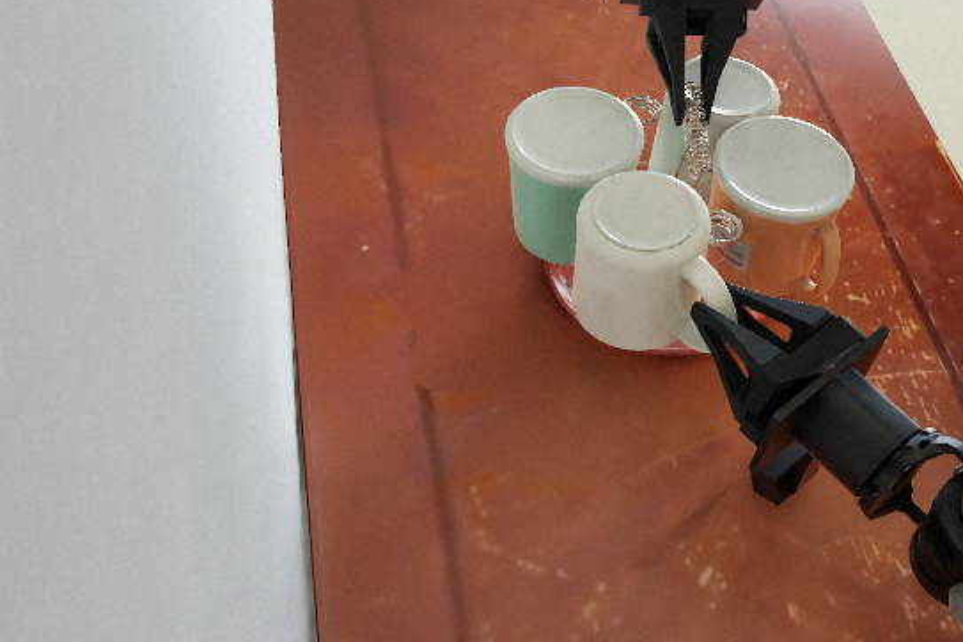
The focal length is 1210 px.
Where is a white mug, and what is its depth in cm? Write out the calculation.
Pixel: (614, 300)
Opposite edges: (653, 349), (658, 172)
Apparent span = √((658 - 653)² + (349 - 172)²) = 177 px
True span ≈ 12.0 cm
Depth = focal length · true span / apparent span = 1210 · 12.0 / 177 = 82.0 cm
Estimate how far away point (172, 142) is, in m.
0.419
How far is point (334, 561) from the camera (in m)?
0.782
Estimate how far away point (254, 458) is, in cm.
56.7
